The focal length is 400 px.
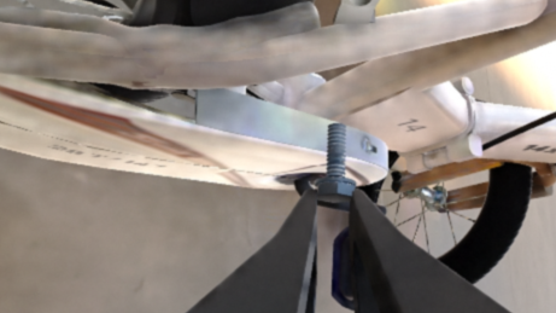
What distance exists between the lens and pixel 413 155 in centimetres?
36.0

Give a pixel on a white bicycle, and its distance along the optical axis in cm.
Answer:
(3, 67), 13.3 cm

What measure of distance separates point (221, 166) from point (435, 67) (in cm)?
14.3

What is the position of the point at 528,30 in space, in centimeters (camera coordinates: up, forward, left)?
(6.0, 18.1, -12.1)

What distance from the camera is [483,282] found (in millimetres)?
1434

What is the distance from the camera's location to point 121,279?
0.398 meters

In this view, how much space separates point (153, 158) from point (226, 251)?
0.961 feet

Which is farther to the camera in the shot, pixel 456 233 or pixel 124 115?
pixel 456 233

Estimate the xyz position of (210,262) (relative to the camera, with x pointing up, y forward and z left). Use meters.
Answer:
(-0.126, 0.481, 0.079)

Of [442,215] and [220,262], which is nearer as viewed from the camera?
[220,262]

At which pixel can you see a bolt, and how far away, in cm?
(326, 189), 10.8 cm

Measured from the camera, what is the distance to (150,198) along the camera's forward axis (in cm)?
43.4

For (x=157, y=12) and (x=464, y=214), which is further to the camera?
(x=464, y=214)

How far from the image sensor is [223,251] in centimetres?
49.9

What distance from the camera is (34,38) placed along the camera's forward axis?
13.1cm

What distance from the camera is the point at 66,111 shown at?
169 millimetres

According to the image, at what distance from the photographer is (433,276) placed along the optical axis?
0.203 feet

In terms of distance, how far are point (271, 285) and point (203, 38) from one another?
98 millimetres

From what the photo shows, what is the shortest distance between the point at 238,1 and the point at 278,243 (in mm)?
90
